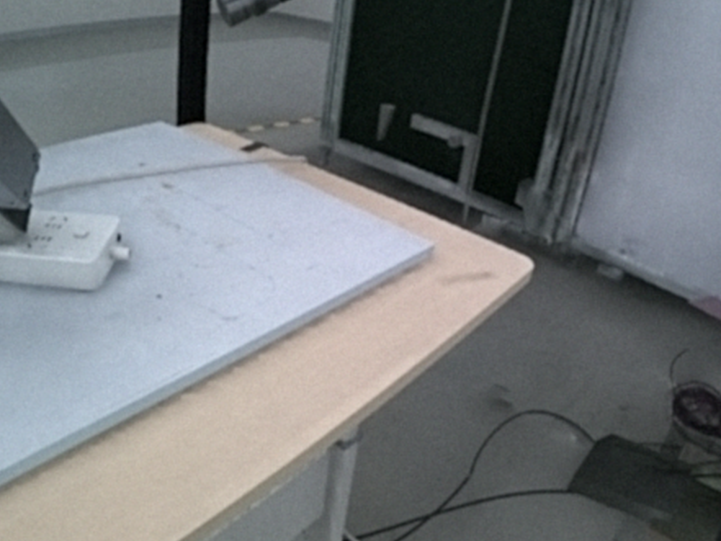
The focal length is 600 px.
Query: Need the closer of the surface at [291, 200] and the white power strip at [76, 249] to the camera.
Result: white power strip at [76, 249]
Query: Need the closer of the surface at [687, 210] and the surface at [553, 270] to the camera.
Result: surface at [687, 210]
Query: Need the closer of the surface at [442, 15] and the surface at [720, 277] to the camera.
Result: surface at [720, 277]
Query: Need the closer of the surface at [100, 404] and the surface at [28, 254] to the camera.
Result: surface at [100, 404]
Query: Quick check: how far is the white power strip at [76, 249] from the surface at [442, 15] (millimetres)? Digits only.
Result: 1916
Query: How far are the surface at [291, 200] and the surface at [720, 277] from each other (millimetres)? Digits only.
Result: 1643
